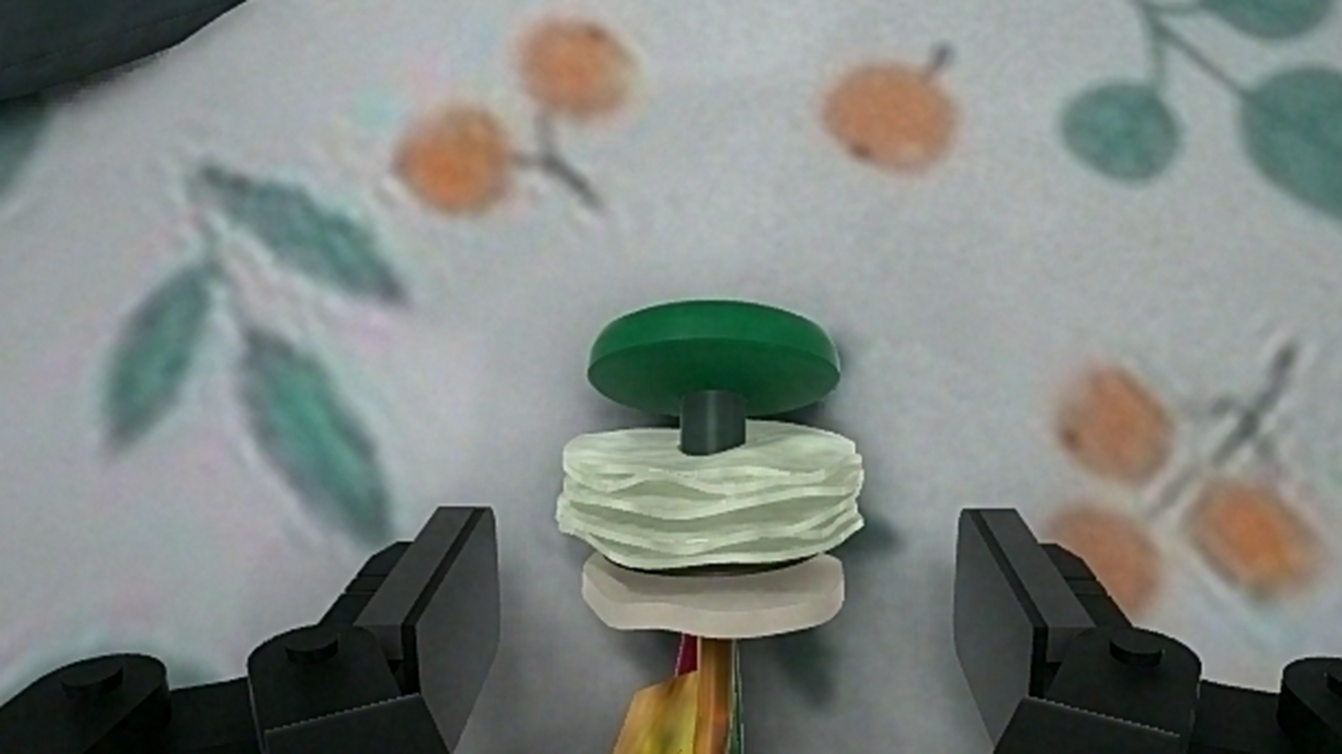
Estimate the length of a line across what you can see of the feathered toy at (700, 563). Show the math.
True span ≈ 3.7 cm
Endpoints: (585, 563), (842, 563)
Span in the image = 842 - 585 = 257 px
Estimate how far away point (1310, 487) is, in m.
0.181
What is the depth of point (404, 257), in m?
0.194
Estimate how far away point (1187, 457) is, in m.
0.183
